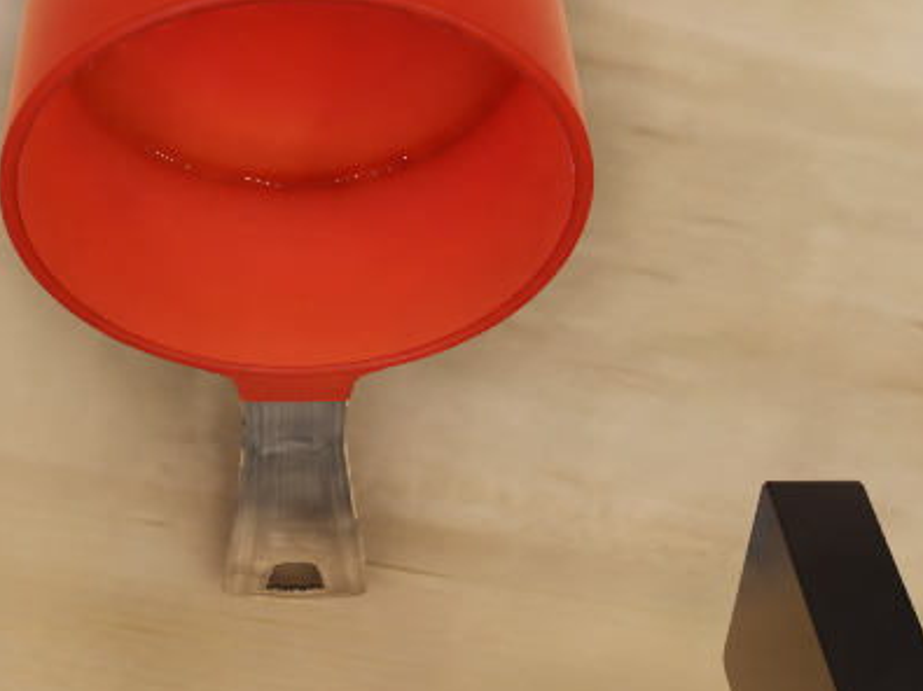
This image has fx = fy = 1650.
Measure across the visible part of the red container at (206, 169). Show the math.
Physical size ≈ 6.4 cm
Opposite edges: (80, 319), (565, 23)
Apparent size = sqrt((565 - 80)^2 + (319 - 23)^2) = 568 px
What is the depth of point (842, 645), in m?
0.11
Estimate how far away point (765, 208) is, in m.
0.22
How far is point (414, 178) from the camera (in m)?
0.21
